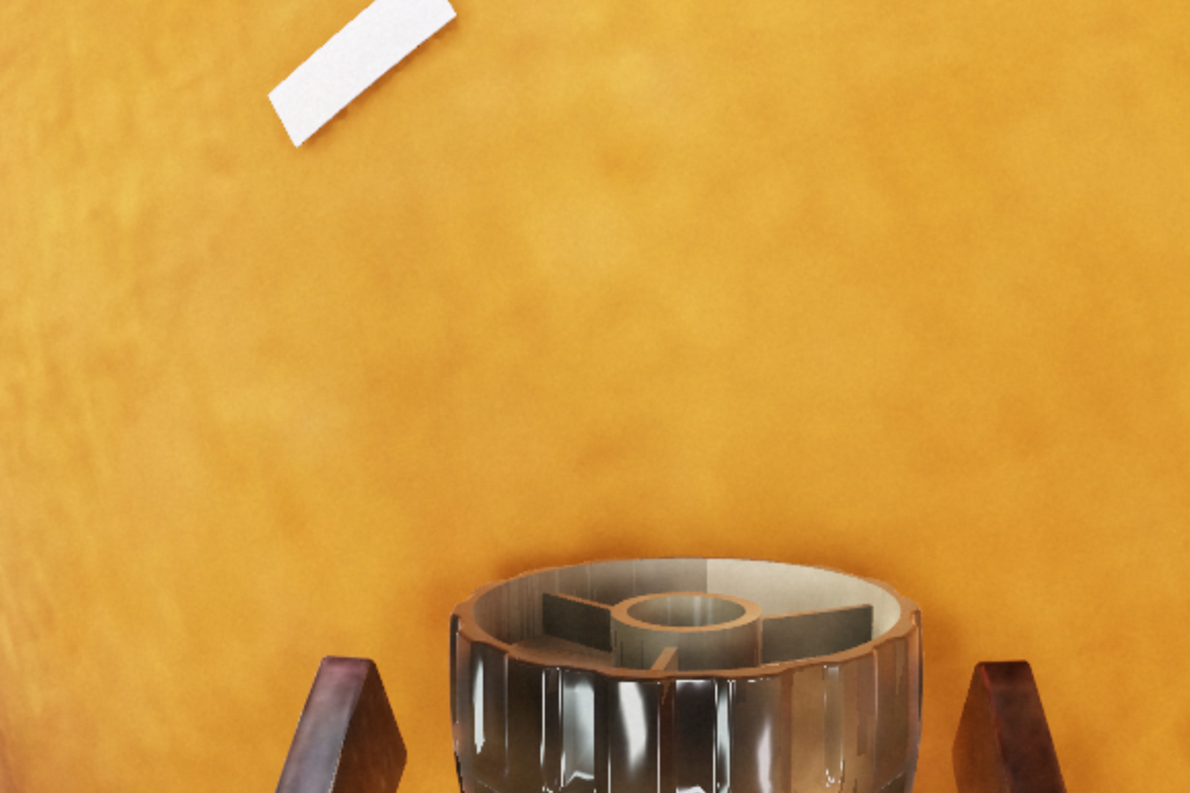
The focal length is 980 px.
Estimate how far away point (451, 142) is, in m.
0.153
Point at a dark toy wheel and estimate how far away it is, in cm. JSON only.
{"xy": [668, 777], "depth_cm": 9.4}
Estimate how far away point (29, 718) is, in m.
0.187
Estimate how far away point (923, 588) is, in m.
0.147
